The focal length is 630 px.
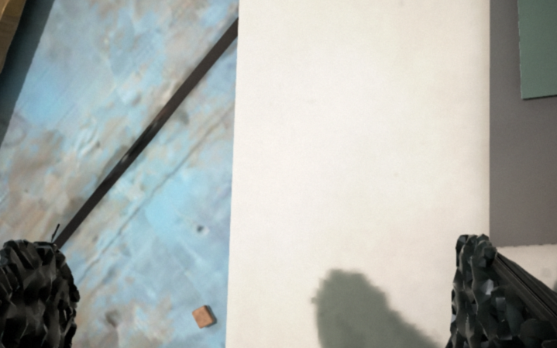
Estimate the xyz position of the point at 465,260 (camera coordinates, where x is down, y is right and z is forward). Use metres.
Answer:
(0.011, 0.025, 0.084)

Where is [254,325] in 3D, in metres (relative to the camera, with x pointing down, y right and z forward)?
(0.038, -0.006, 0.159)

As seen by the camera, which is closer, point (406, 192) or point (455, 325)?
point (455, 325)

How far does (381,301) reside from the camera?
148 millimetres

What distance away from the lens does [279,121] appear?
151 millimetres

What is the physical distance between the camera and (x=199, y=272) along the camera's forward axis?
0.761 feet

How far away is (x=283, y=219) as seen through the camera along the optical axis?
153 millimetres

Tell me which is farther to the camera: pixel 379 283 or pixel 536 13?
pixel 379 283

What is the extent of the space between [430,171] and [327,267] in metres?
0.033

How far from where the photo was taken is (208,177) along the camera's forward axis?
8.89 inches

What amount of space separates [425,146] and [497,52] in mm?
25

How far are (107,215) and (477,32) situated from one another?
16.0 centimetres

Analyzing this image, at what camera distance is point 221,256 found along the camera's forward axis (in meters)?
0.228

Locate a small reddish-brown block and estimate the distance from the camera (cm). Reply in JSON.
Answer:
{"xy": [206, 315], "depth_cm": 22.9}

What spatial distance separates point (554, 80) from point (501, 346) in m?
0.072

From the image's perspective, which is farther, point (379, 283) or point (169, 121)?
point (169, 121)

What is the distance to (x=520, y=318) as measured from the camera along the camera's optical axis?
0.224 ft

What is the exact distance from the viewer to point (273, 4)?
148 mm
